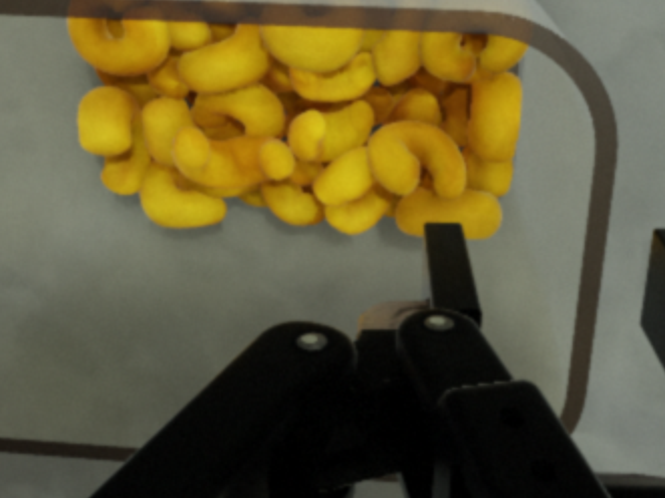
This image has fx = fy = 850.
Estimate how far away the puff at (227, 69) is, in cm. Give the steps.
Actual size ≈ 1.5 cm
Endpoints: (215, 44), (236, 87)
Apparent size = sqrt((236 - 215)^2 + (87 - 44)^2) = 48 px
Distance = focal length * actual size / apparent size = 850 * 1.5 / 48 = 26.6 cm
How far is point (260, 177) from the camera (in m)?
0.279
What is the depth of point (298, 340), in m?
0.118
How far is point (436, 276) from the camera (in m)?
0.142
